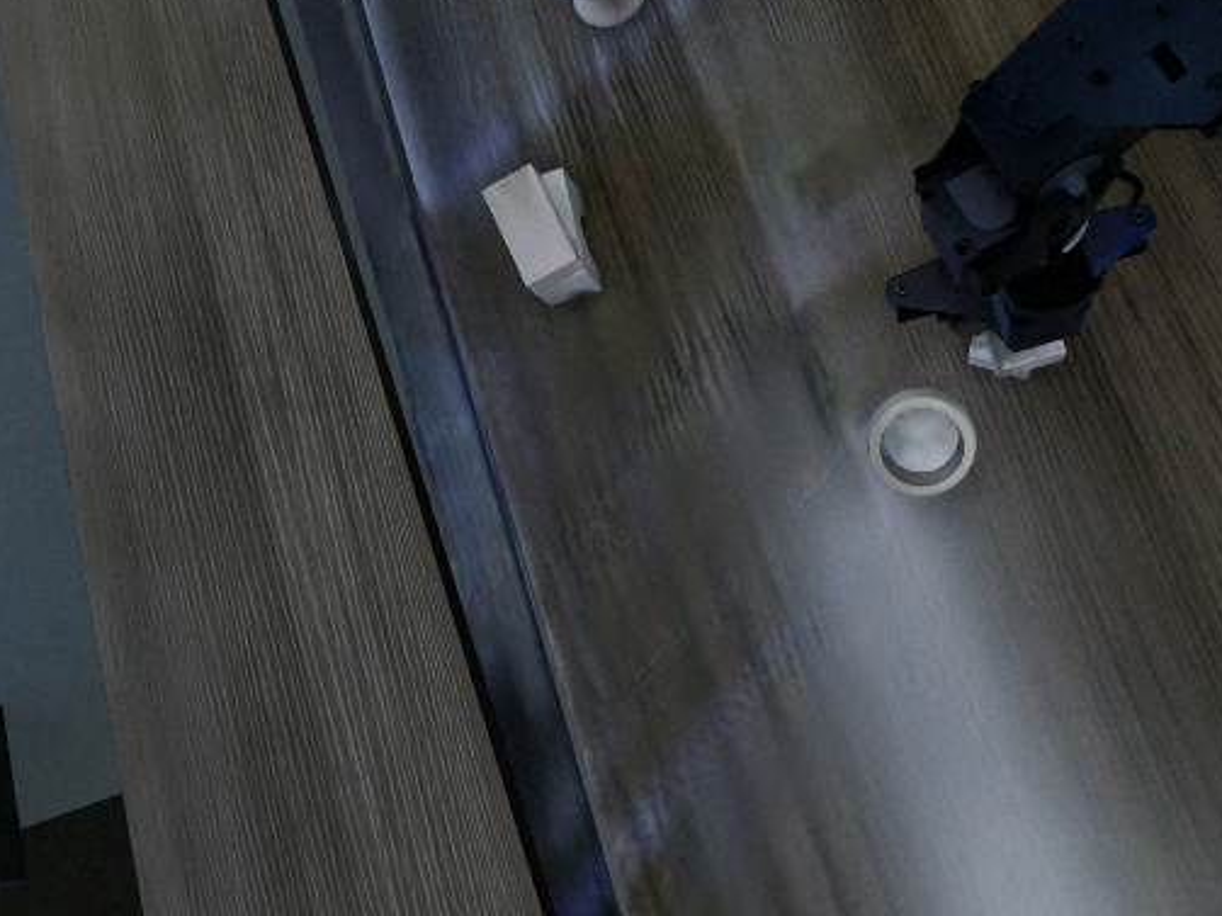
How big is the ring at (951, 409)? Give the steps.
Actual size ≈ 4.1 cm
Opposite edges: (867, 442), (976, 442)
Size in the image = 976 − 867 = 109 px
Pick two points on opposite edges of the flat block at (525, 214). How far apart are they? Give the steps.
Actual size ≈ 6.0 cm
Opposite edges: (507, 177), (559, 281)
Size in the image = √((559 − 507)² + (281 − 177)²) = 116 px
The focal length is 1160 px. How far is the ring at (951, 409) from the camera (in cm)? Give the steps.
Depth = focal length × actual size / size in the image = 1160 × 4.1 / 109 = 43.6 cm
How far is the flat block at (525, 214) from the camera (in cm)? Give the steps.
Depth = focal length × actual size / size in the image = 1160 × 6.0 / 116 = 60.0 cm
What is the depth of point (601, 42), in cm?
64.3
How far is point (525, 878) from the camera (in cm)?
42.2
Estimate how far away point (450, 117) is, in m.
0.656
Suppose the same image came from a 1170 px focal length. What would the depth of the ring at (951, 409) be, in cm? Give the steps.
Depth = focal length × actual size / size in the image = 1170 × 4.1 / 109 = 44.0 cm
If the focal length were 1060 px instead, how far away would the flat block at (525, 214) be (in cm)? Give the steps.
Depth = focal length × actual size / size in the image = 1060 × 6.0 / 116 = 54.8 cm
